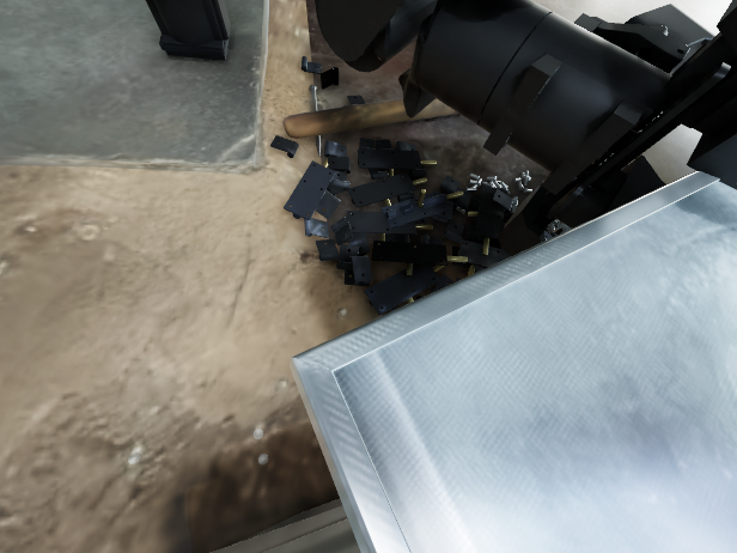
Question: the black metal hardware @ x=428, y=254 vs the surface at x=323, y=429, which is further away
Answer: The black metal hardware @ x=428, y=254

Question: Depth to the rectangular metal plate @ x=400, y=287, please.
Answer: 10.8 inches

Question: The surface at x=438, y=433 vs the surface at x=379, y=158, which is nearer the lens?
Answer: The surface at x=438, y=433

